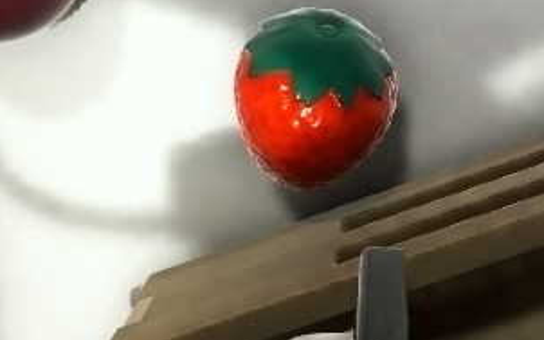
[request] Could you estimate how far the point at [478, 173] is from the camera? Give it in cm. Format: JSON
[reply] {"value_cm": 26.1}
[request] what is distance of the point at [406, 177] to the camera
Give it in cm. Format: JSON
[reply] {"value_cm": 27.9}
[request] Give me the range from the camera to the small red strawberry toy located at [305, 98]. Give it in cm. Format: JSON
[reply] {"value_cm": 22.9}
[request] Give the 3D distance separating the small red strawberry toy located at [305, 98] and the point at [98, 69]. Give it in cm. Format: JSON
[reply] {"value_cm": 7.9}
